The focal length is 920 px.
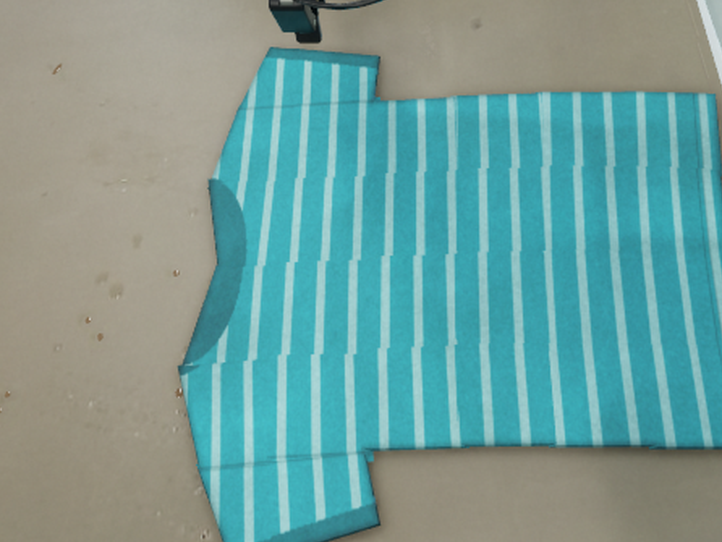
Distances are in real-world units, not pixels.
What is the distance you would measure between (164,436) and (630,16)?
1.835 ft

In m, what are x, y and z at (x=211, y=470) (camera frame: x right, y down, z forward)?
(-0.111, 0.147, 0.684)

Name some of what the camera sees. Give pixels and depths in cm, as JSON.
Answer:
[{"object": "polo shirt", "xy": [462, 248], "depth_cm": 75.3}]

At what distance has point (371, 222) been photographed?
2.534ft

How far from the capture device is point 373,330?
0.725m

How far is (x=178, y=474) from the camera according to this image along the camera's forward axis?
690 millimetres

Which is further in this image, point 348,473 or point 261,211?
point 261,211

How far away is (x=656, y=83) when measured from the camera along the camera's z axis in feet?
2.685

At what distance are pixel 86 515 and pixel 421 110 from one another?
436mm

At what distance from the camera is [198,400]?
711 mm

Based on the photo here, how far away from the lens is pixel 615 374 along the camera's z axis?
0.690 metres

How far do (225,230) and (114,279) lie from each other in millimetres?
102

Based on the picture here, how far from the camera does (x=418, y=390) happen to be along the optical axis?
0.698 m

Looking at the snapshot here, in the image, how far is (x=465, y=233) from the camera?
75.9cm

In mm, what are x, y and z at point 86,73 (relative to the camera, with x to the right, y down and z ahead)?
(-267, -192, 889)

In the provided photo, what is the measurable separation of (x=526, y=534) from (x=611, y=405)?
113 mm

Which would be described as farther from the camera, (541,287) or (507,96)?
(507,96)
